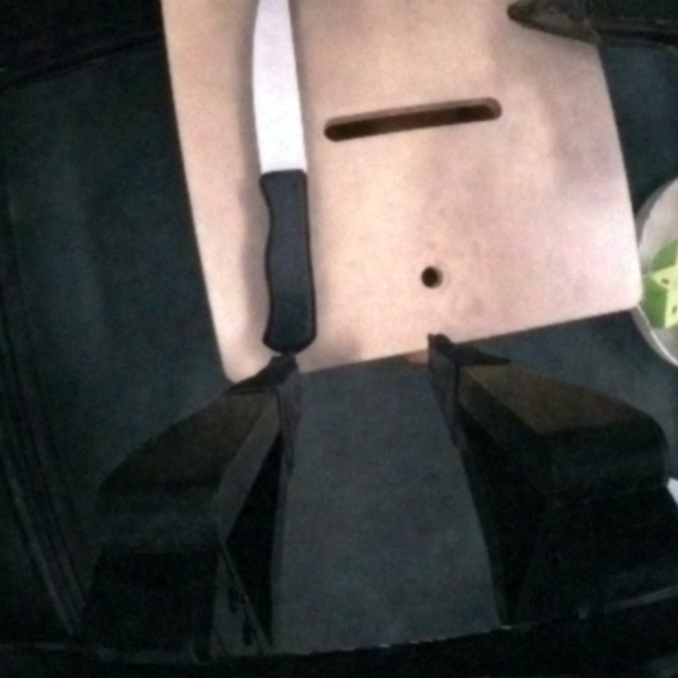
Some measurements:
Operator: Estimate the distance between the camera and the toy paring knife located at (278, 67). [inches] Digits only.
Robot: 6.2
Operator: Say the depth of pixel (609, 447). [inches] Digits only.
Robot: 2.8
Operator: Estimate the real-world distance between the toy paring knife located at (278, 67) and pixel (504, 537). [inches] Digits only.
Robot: 5.7
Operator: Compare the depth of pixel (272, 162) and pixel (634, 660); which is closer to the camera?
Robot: pixel (634, 660)
